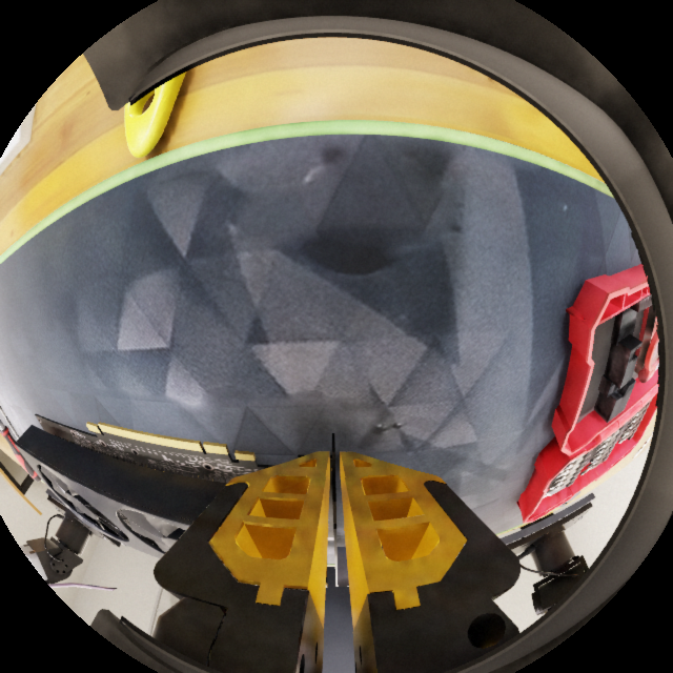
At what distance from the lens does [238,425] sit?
0.09 m

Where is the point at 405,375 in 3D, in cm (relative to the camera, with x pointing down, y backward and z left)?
(1.3, -8.5, -2.3)

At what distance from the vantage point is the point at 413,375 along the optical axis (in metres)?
0.09

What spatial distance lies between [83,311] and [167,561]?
3.92 inches

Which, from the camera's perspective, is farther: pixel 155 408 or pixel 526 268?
pixel 155 408

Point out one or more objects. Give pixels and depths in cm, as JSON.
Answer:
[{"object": "red screwdriver bit case", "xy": [582, 420], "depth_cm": 10.0}]

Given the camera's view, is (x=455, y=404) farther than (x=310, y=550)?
Yes

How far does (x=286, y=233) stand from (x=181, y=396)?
2.86 inches

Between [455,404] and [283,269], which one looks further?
[455,404]

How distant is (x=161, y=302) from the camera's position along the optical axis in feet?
0.23

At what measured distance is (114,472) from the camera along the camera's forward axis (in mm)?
87

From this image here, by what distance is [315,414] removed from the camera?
91mm

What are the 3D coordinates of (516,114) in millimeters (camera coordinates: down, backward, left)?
(-73, -49, -59)

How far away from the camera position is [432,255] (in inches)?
2.67

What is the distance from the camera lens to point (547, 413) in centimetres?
9.9

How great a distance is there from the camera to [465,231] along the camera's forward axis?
0.07 metres

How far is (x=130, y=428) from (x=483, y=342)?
0.16 meters

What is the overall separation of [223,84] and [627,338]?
193 millimetres
